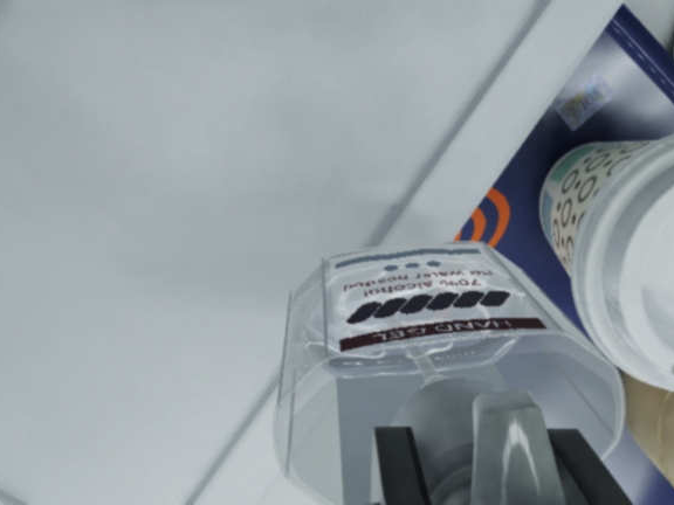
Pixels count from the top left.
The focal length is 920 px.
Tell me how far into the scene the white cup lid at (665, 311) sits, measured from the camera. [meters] roughly 0.293 m
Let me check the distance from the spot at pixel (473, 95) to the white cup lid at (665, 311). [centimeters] roughly 10.2 cm
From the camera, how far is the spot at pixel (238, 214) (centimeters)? roughly 33.9 cm
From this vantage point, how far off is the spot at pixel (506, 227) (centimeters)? roughly 41.7 cm
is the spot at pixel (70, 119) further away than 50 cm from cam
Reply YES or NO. NO
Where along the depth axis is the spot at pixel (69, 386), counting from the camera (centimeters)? roughly 35.1 cm
